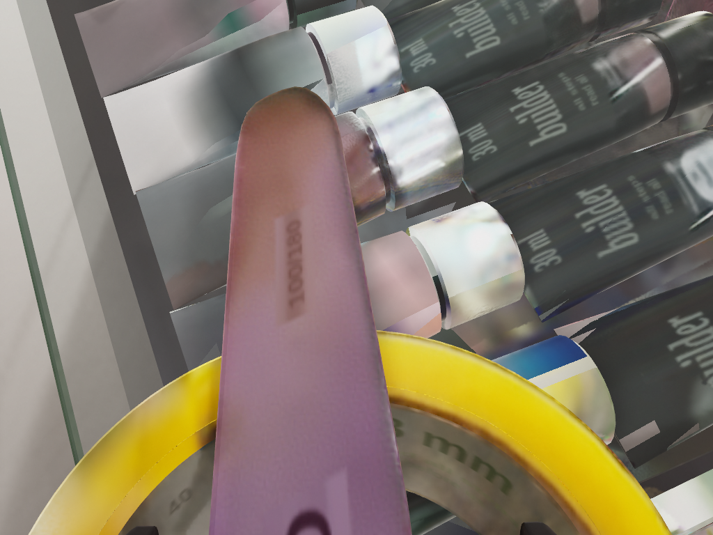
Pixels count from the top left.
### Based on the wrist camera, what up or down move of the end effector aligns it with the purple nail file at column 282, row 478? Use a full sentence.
The gripper's vertical error to the purple nail file at column 282, row 478, expressed in its own frame, is 0.007 m up.

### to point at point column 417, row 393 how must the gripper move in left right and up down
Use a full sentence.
The sideways and vertical offset from the gripper's axis to point column 417, row 393 is 0.013 m right and 0.008 m up.

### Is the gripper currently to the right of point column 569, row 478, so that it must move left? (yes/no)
No

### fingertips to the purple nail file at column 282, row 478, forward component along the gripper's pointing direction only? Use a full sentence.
In the gripper's forward direction, the gap from the tips to the purple nail file at column 282, row 478 measures 0.007 m.

